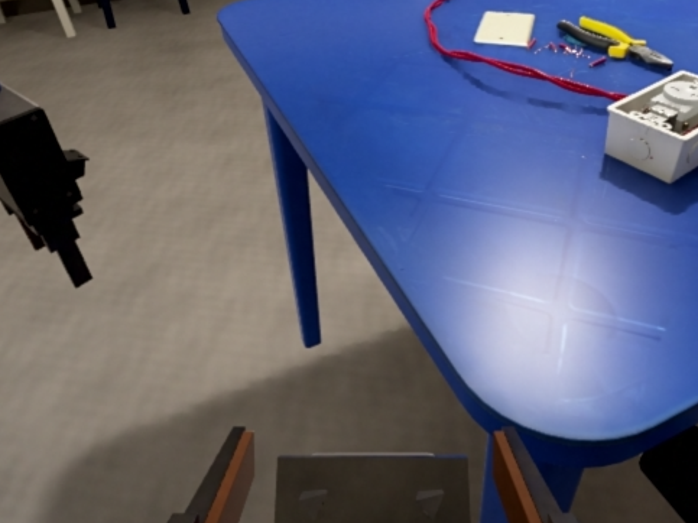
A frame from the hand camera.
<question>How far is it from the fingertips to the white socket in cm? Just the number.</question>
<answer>40</answer>
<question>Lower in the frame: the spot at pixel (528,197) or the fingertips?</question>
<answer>the fingertips</answer>
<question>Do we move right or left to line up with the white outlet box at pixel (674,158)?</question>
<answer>right</answer>
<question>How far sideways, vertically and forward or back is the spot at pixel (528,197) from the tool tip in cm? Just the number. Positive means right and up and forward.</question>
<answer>[12, 5, 28]</answer>
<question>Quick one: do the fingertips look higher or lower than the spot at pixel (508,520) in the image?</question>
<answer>higher</answer>
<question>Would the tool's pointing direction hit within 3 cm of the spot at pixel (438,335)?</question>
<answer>no</answer>
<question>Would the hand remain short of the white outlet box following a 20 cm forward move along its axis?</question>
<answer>yes</answer>
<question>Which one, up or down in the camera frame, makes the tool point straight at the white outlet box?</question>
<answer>up</answer>
